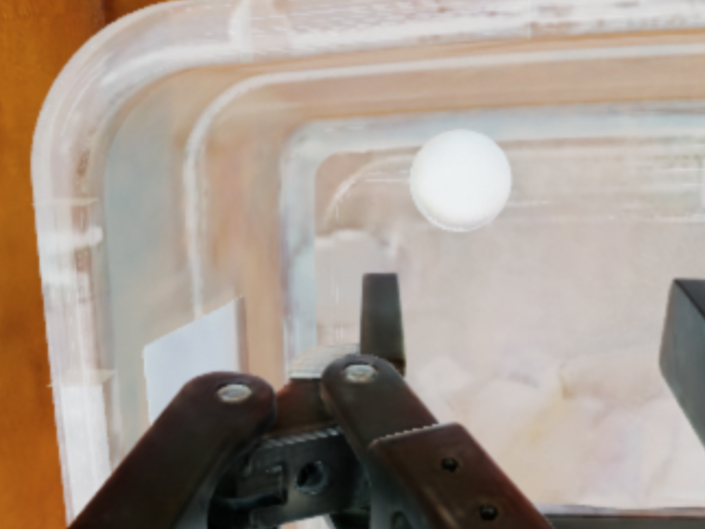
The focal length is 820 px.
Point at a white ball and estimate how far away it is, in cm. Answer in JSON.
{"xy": [448, 169], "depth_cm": 27.6}
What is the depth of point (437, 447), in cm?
9.9
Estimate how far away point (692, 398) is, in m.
0.152
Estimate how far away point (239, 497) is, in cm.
11.9
